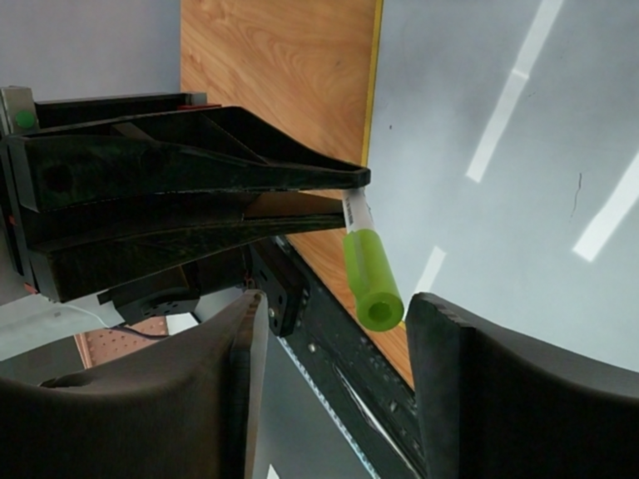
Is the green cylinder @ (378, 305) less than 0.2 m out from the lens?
yes
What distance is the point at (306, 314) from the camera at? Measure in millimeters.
485 mm.
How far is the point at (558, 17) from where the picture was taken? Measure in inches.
Approximately 8.5 in.
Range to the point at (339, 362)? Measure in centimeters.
45.1 cm, roughly.
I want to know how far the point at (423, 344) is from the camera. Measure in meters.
That's 0.106 m.
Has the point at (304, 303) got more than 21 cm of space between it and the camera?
yes
